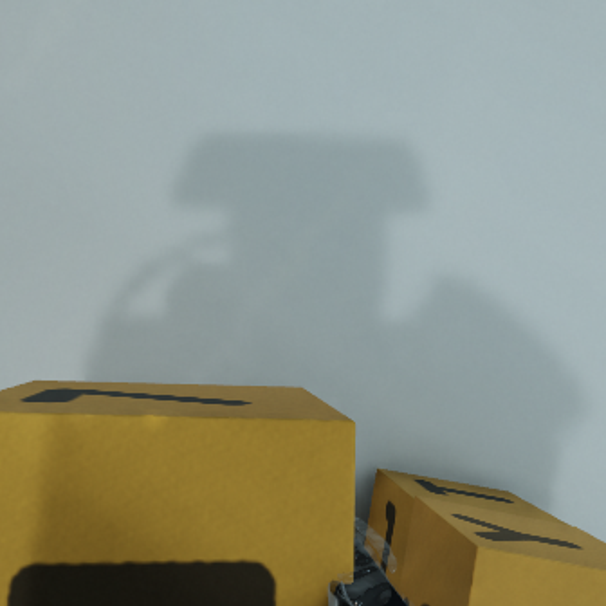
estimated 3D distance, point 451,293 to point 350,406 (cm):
6
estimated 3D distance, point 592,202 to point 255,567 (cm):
24
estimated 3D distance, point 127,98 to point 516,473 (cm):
20
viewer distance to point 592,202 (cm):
28
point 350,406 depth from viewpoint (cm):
27
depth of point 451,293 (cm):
28
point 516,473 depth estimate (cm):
28
